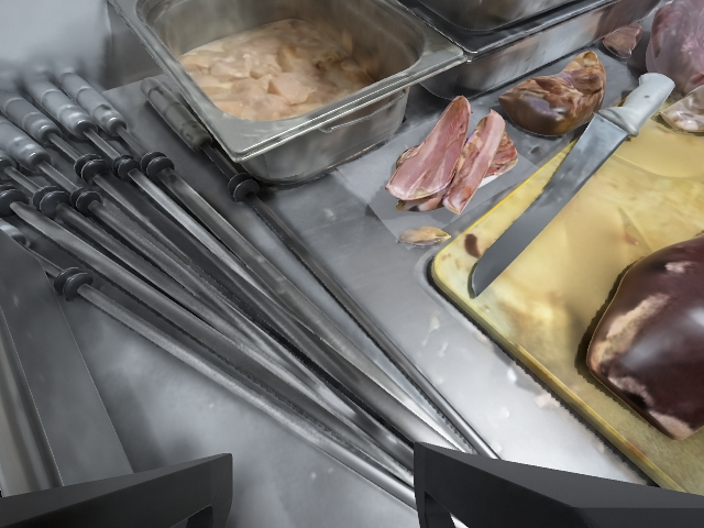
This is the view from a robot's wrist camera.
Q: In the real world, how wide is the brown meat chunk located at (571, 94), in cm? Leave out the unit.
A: 7.3
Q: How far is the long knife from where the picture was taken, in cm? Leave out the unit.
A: 38.7
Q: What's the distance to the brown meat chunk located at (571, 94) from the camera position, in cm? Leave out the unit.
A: 43.3
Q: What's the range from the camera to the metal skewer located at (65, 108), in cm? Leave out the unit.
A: 42.1
